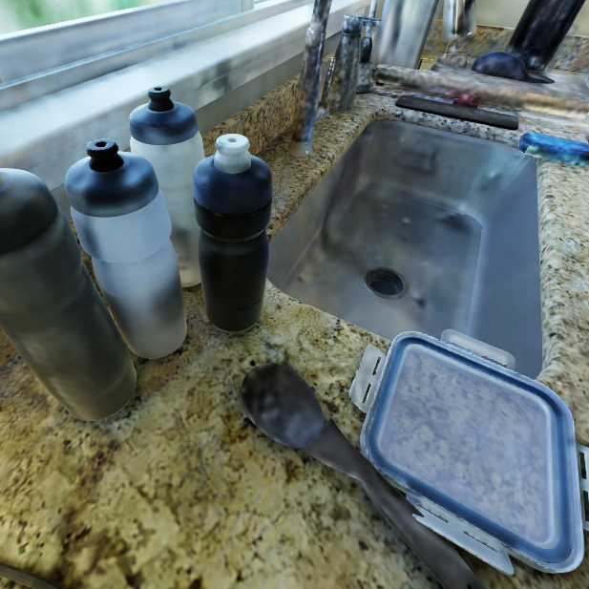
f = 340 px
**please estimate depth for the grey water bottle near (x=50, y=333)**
Depth: 206 mm.

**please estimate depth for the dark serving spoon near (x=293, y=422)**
Depth: 347 mm.

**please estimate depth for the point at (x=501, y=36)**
Depth: 1295 mm.

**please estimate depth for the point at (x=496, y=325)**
Depth: 700 mm.

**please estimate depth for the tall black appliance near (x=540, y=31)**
Depth: 1089 mm.

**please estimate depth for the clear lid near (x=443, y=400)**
Depth: 389 mm.

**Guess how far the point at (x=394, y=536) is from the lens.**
It's 306 mm away.

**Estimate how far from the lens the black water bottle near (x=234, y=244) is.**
Approximately 297 mm.

